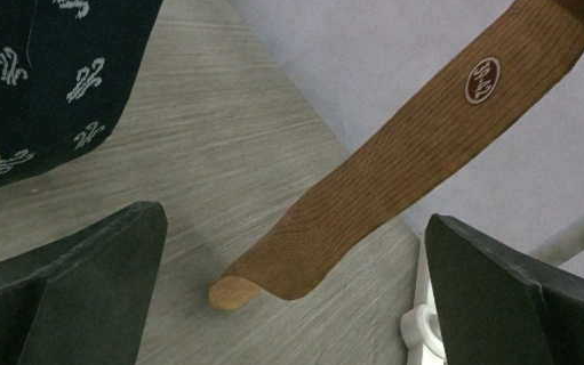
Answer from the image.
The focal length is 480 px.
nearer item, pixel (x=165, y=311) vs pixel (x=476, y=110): Pixel (x=476, y=110)
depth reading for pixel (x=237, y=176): 47.8 centimeters
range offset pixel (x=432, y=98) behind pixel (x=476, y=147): 4.6 centimeters
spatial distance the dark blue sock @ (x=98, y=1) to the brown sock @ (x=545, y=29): 17.0 centimeters
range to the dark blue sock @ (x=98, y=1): 19.4 centimeters
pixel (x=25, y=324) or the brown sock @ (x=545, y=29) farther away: The brown sock @ (x=545, y=29)
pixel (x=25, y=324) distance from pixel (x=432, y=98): 19.3 centimeters
